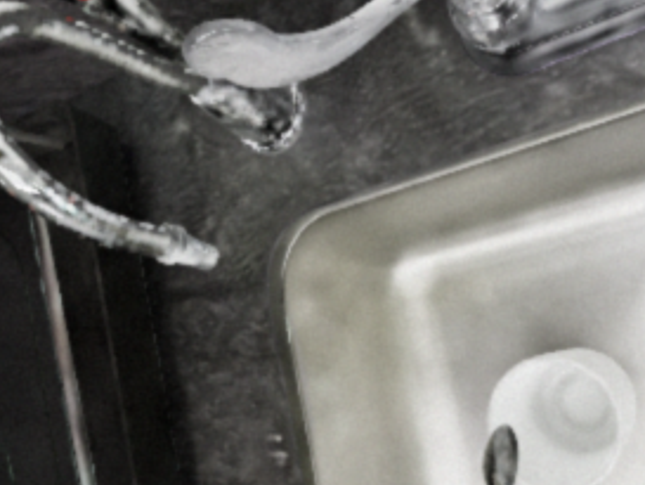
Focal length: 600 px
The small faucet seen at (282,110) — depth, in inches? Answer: Roughly 13 inches from the viewpoint.
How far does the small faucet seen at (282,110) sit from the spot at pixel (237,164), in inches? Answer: Roughly 2 inches in a straight line.
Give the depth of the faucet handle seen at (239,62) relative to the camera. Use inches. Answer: That's 10 inches.
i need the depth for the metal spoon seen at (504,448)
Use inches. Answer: The camera is 11 inches from the metal spoon seen at (504,448).
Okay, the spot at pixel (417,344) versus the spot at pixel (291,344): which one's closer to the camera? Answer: The spot at pixel (291,344) is in front.
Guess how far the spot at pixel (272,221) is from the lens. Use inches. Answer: It's 14 inches away.
